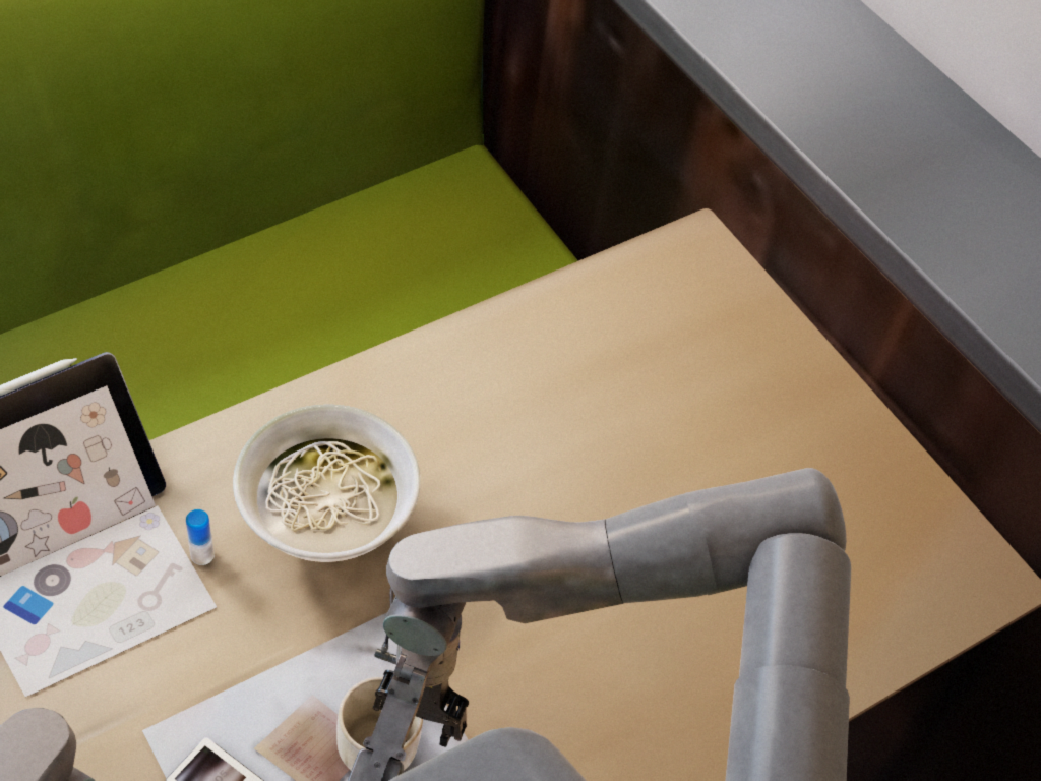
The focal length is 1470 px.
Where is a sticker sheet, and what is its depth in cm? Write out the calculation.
Location: (78, 473)
Opposite edges: (28, 418), (78, 540)
Apparent span = √((78 − 28)² + (540 − 418)²) = 132 px
Real span ≈ 15.3 cm
Distance = focal length × real span / apparent span = 1470 × 15.3 / 132 = 170.4 cm
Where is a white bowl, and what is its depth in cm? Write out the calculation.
Location: (369, 478)
Opposite edges: (247, 442), (406, 522)
Apparent span = √((406 − 247)² + (522 − 442)²) = 178 px
Real span ≈ 20.6 cm
Distance = focal length × real span / apparent span = 1470 × 20.6 / 178 = 170.1 cm
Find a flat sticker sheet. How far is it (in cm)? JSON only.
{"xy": [92, 622], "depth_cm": 160.6}
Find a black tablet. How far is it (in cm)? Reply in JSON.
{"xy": [18, 402], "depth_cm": 161.5}
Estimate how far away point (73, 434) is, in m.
1.648
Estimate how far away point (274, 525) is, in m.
1.631
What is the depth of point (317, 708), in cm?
156.8
